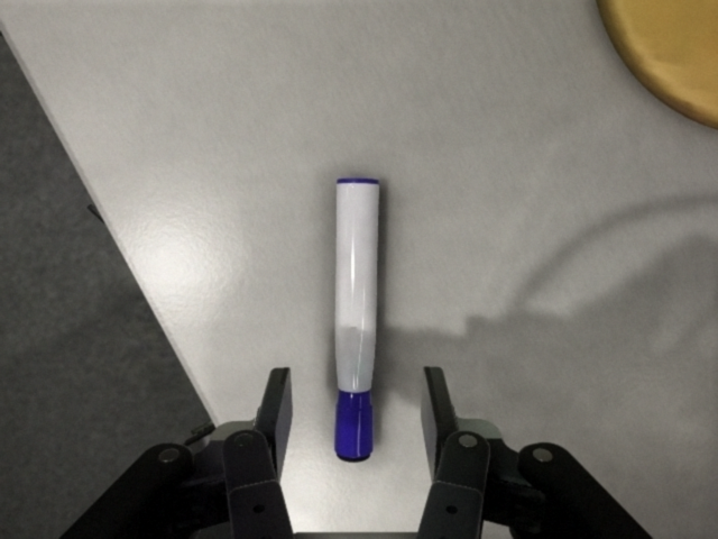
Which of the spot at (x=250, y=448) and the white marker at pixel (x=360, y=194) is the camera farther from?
white marker at pixel (x=360, y=194)
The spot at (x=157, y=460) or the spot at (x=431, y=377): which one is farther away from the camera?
spot at (x=431, y=377)
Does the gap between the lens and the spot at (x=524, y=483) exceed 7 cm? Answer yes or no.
Yes
